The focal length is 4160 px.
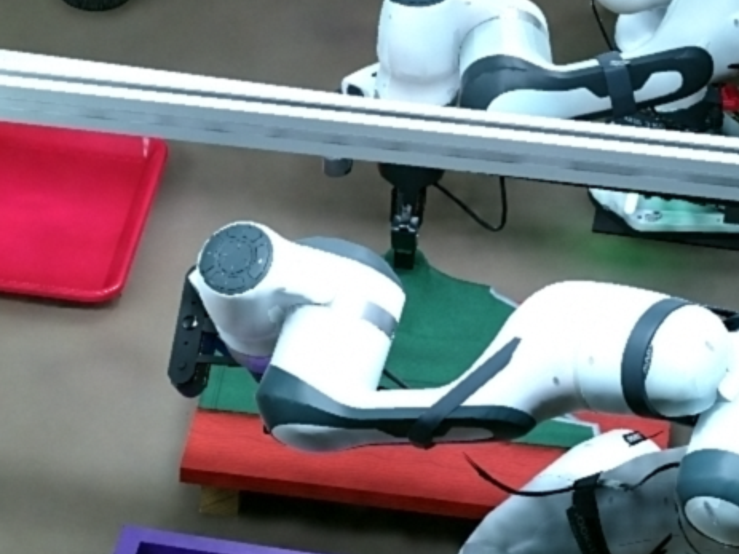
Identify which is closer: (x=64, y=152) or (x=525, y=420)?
(x=525, y=420)

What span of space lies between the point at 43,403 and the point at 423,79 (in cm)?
56.2

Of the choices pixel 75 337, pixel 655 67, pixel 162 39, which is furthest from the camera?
pixel 162 39

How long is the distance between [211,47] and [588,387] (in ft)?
5.463

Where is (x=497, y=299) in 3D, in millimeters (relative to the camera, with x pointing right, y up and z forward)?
(139, -24, 4526)

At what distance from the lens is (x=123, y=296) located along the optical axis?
15.272 ft

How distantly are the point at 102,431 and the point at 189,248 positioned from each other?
1.160 ft

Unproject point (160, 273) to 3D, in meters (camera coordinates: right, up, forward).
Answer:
(-0.236, 0.004, 4.693)

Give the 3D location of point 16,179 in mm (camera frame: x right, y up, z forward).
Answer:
(-409, 113, 4823)

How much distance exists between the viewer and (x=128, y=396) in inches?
177.41

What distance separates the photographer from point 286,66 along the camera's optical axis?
5.053 meters

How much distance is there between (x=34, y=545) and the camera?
169.11 inches

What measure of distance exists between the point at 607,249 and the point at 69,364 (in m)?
0.655

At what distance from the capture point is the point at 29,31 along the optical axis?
508.8 cm

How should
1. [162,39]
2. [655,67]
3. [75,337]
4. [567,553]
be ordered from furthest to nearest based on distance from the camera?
1. [162,39]
2. [75,337]
3. [655,67]
4. [567,553]

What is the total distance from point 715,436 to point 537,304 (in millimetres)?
191

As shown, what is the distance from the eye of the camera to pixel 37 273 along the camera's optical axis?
467.4 cm

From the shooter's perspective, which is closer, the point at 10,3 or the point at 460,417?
the point at 460,417

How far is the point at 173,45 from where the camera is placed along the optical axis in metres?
5.078

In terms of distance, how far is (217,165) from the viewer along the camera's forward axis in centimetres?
487.4

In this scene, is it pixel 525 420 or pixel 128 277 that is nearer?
pixel 525 420

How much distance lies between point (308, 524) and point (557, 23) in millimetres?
1042

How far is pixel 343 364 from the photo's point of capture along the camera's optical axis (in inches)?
142.08
